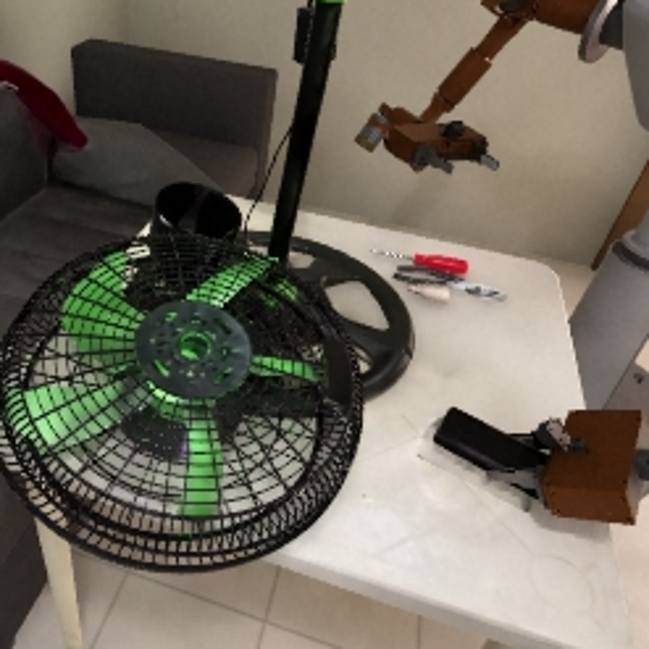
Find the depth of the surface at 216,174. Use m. 2.130 m or so.
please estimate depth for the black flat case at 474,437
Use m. Approximately 0.846 m.
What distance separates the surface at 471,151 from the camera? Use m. About 1.152 m from the camera.
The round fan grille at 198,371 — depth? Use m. That's 0.731 m.
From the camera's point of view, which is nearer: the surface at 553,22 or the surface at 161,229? The surface at 161,229, I think.
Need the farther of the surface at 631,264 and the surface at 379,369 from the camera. the surface at 631,264
